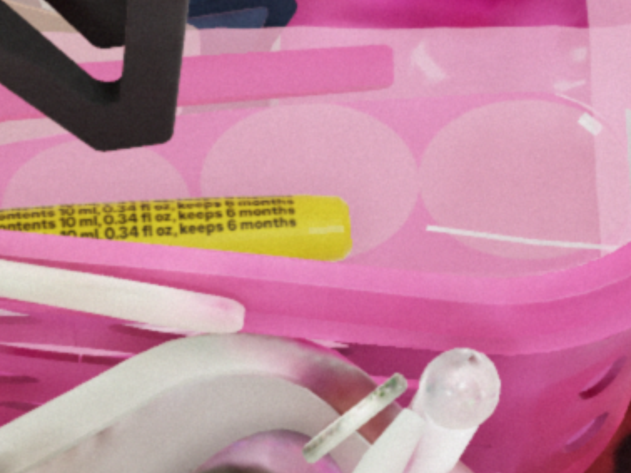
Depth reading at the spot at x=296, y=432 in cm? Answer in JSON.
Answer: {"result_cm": 72.7}
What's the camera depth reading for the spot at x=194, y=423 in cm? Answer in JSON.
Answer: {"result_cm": 72.1}
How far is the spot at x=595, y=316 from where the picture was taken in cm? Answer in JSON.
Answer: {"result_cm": 71.3}
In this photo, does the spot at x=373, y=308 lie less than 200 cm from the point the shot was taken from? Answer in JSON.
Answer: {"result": true}
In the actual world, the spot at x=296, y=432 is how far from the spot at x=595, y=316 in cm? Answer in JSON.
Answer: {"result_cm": 5.6}
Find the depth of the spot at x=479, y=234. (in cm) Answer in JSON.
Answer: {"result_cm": 81.0}
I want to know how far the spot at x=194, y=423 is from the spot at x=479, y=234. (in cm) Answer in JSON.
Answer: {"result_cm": 10.8}
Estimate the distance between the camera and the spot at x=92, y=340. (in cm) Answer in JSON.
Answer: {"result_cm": 75.1}
